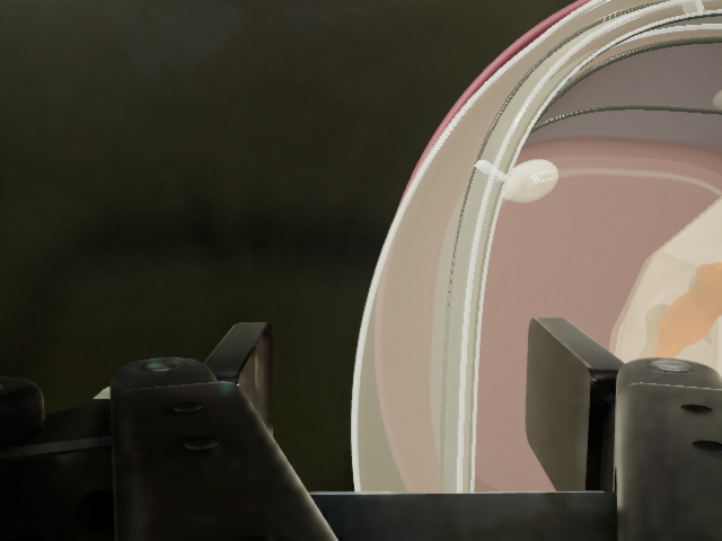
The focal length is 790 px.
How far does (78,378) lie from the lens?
0.664 ft

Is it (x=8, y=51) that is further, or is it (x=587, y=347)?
(x=8, y=51)

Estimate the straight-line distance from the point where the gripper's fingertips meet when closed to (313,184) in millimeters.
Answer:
81

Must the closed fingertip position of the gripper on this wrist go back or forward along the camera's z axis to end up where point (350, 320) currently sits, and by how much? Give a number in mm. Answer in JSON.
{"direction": "forward", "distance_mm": 73}

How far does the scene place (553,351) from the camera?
120mm

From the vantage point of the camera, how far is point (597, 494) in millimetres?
64

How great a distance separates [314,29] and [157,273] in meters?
0.075

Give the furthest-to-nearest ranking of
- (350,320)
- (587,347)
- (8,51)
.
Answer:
1. (350,320)
2. (8,51)
3. (587,347)

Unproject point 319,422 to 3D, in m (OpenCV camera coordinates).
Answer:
(-0.011, 0.042, 0.216)

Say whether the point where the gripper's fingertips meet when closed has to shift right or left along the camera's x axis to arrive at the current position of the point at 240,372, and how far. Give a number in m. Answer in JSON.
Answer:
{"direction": "left", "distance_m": 0.022}

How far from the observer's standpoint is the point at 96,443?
8.6cm

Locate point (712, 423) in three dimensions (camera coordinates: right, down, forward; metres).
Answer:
(0.027, 0.012, 0.061)

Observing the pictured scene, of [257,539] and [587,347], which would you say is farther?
[587,347]

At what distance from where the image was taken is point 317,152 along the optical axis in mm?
207

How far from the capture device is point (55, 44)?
0.192 meters

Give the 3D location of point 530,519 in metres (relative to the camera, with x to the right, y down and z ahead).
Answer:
(0.013, 0.019, 0.059)

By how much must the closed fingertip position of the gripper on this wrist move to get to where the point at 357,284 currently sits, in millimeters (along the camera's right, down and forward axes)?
(-8, -15, 72)

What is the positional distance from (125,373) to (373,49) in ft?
0.457

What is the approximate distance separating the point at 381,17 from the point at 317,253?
64mm

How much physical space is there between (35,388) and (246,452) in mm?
45

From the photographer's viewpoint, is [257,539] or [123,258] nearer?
[257,539]

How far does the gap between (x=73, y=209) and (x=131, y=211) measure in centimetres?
1.4

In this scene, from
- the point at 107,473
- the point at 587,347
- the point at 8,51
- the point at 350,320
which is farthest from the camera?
the point at 350,320

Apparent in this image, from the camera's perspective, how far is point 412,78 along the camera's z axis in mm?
210

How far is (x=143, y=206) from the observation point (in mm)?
200

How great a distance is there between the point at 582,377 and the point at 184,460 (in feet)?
0.216

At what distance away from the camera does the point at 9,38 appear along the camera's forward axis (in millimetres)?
190
